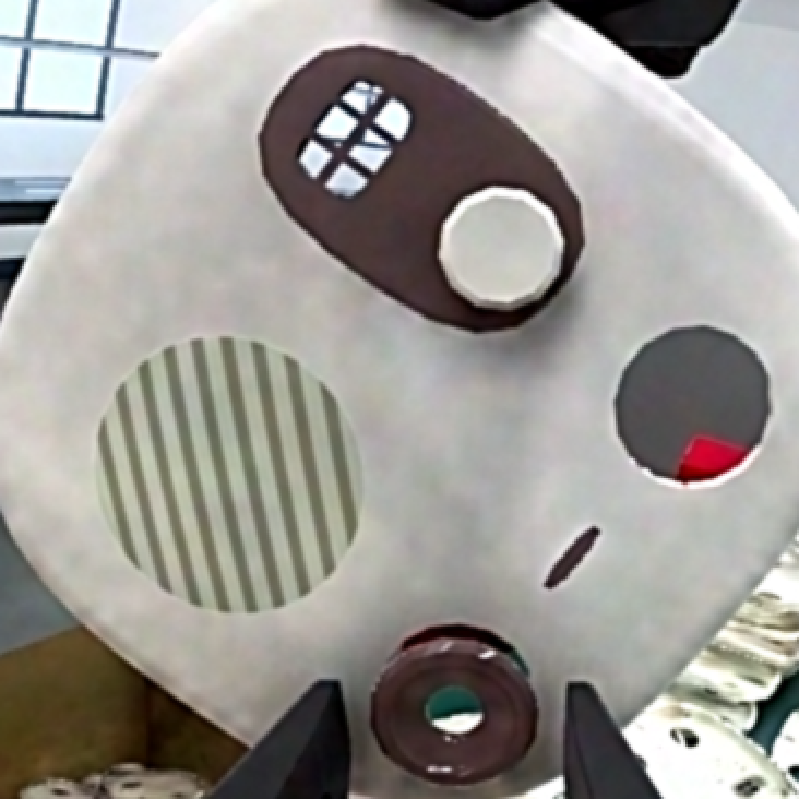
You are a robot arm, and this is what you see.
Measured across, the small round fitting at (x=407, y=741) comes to 2 centimeters.
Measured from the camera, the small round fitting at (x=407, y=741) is 11 centimeters away.
